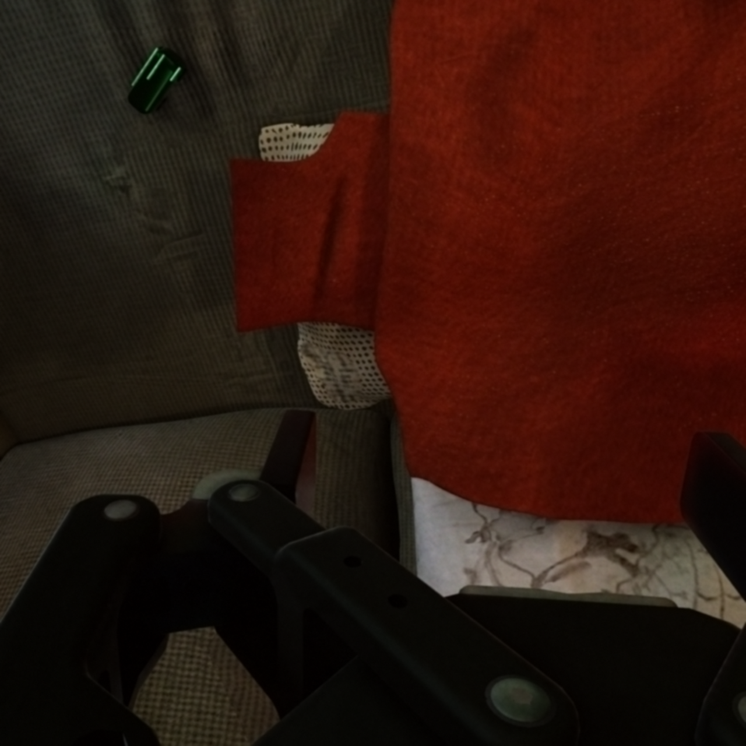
Operator: What's the along-axis gap between the gripper tips and the spot at pixel (595, 566)?
(a) 469 mm
(b) 910 mm
(c) 241 mm
Robot: (c)
Operator: To grab the spot at pixel (595, 566), do I steer left or right?
(a) left
(b) right
Robot: (b)
Operator: For alignment with the spot at pixel (348, 362), what lateral step should the arm take?
(a) left: 66 mm
(b) right: 66 mm
Robot: (a)
Operator: Checking alignment with the spot at pixel (539, 557): does the arm go left or right?
(a) right
(b) left
Robot: (a)
Operator: If the gripper moves 970 mm in the direction it points, is it still short of the spot at pixel (348, 362), or not?
(a) No
(b) Yes
Robot: (a)
Operator: how far in front of the tool tip is the spot at pixel (539, 557), along the approach
(a) 244 mm
(b) 121 mm
(c) 60 mm
Robot: (a)
